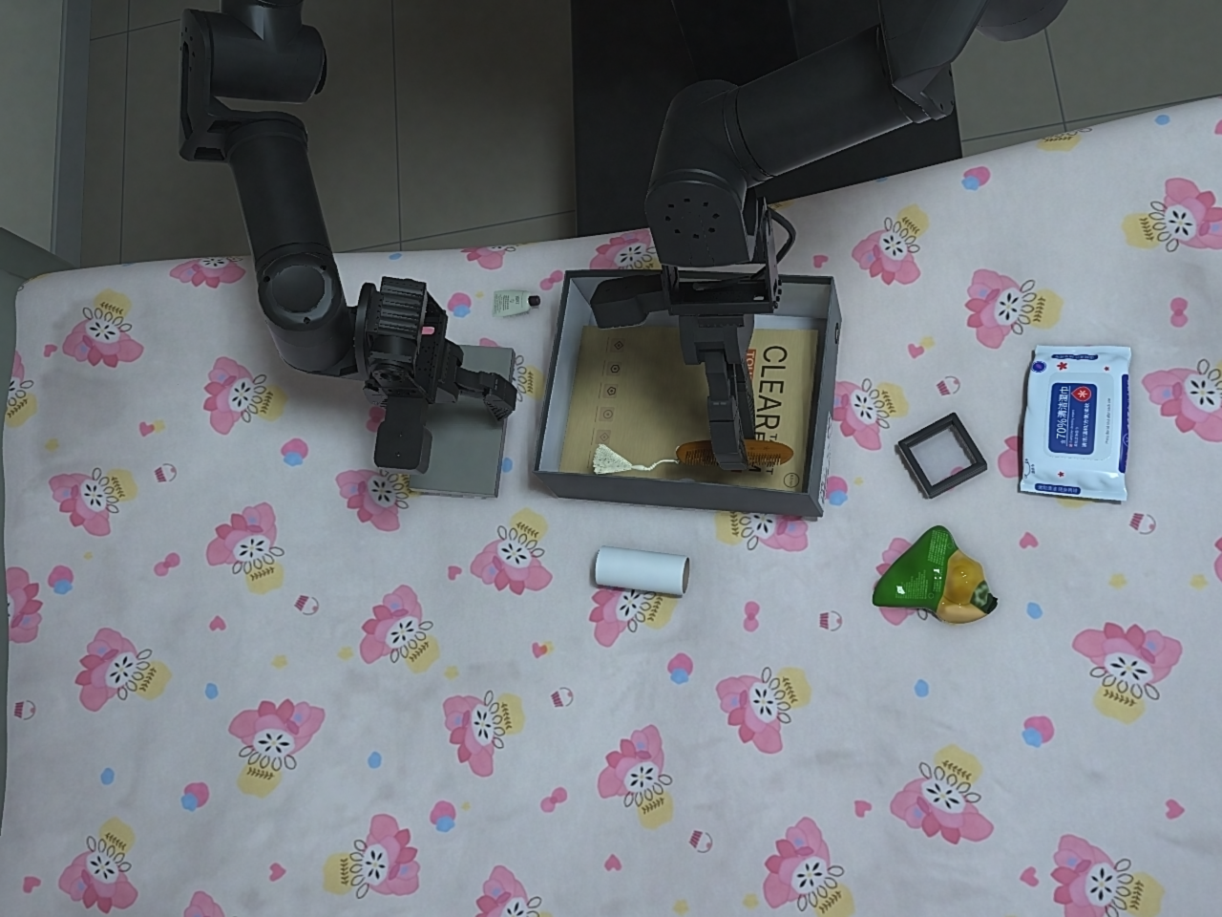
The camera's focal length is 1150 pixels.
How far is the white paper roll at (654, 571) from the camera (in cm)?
129.5
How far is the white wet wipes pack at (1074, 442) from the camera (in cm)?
125.0
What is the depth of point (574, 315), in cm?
133.5
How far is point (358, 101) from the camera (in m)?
2.27
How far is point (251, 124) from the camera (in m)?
1.10
